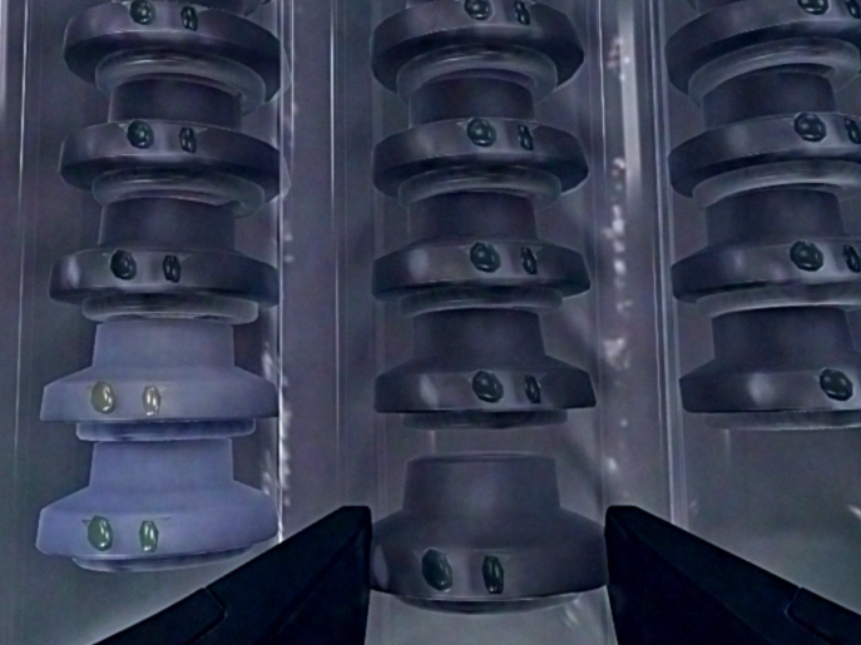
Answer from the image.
Measured at the fingertips, my distance to the blue-grey round flanged component located at (162, 383) is 2 inches.
